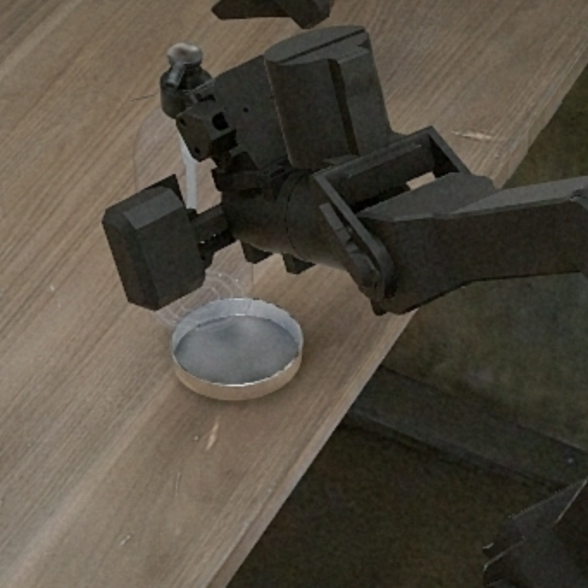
estimated depth of the surface at <130, 373>: 1.34 meters
estimated depth of the surface at <268, 471>: 1.27 meters
estimated depth of the surface at <90, 240>: 1.44 meters
